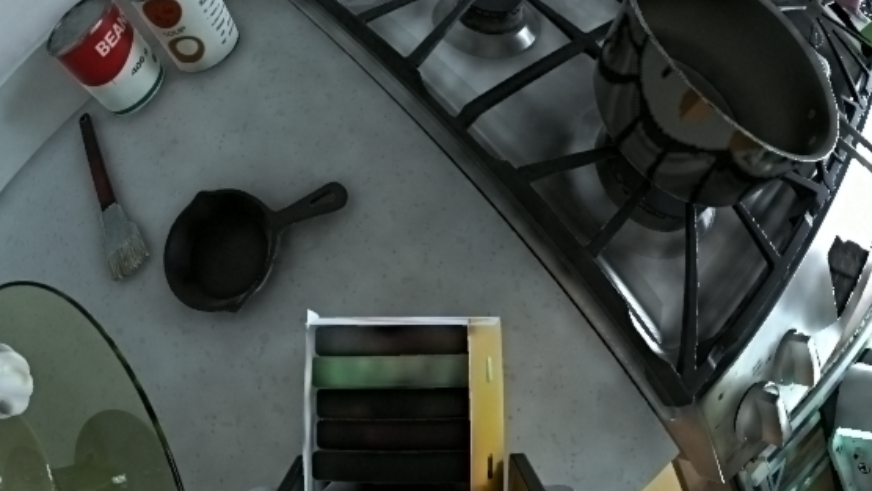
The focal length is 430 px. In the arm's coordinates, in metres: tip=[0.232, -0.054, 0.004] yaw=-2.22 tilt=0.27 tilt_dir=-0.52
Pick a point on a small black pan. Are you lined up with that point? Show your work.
Small black pan: pixel (223, 275)
Spot straight below the gripper: (413, 435)
Gap right in the image ~ -0.144 m
Gap up in the image ~ 0.112 m
Image right, in the arm's axes = (cos(yaw), sin(yaw)) = (cos(-2.22), sin(-2.22)) = (-0.605, -0.797)
Image up, in the arm's axes = (-sin(yaw), cos(yaw)) = (0.797, -0.605)
Move = gap right * image right + gap up * image up = -0.144 * (-0.605, -0.797) + 0.112 * (0.797, -0.605) = (0.176, 0.047) m
Target = tip + move = (0.232, -0.054) + (0.176, 0.047) = (0.408, -0.007) m
Distance to move = sqrt(0.176**2 + 0.047**2) = 0.182 m
Lined up (within 0.02 m)? 0.182 >= 0.02, so no
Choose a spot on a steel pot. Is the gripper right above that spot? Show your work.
Steel pot: pixel (737, 121)
Spot straight below the gripper: (413, 435)
Gap right in the image ~ 0.278 m
Gap up in the image ~ 0.230 m
Image right, in the arm's axes = (cos(yaw), sin(yaw)) = (cos(-2.22), sin(-2.22)) = (-0.605, -0.797)
Image up, in the arm's axes = (-sin(yaw), cos(yaw)) = (0.797, -0.605)
Move = gap right * image right + gap up * image up = 0.278 * (-0.605, -0.797) + 0.230 * (0.797, -0.605) = (0.015, -0.361) m
Target = tip + move = (0.232, -0.054) + (0.015, -0.361) = (0.247, -0.415) m
Distance to move = sqrt(0.015**2 + (-0.361)**2) = 0.361 m
Lined up (within 0.02 m)? 0.361 >= 0.02, so no
